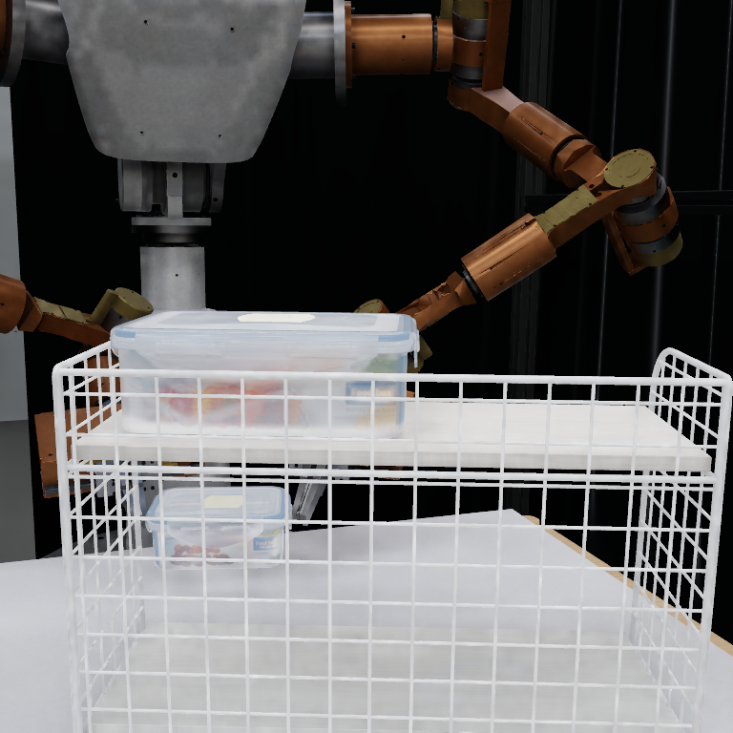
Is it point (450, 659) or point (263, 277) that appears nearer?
point (450, 659)

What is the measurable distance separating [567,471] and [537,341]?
13.71 inches

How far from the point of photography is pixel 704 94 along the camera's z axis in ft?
5.791

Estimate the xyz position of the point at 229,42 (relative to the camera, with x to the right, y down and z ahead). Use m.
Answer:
(-0.179, -0.423, 1.117)

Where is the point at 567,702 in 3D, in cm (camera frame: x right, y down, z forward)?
(13.7, 22.9, 58.2)

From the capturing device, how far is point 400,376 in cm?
49.2

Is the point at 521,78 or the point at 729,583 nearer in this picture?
the point at 729,583

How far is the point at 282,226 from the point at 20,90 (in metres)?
0.589

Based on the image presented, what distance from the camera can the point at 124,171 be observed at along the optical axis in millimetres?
1282

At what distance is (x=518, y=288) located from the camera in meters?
1.985

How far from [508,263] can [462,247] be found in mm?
1076

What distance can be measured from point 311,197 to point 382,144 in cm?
19.8

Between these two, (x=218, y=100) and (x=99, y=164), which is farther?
(x=99, y=164)

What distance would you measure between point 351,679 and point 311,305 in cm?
147.5

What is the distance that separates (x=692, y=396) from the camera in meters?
1.848

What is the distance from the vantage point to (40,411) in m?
1.796

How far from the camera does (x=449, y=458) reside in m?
0.512

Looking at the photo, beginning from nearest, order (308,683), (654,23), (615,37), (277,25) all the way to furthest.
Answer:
(308,683)
(277,25)
(654,23)
(615,37)

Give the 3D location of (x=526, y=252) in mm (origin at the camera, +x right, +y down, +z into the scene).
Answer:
(178, -127, 954)

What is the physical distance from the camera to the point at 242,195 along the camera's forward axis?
6.080ft

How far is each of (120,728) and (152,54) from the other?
2.787ft

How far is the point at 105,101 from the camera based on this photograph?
3.751 feet

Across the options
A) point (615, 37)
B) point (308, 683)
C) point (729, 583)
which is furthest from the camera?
point (615, 37)
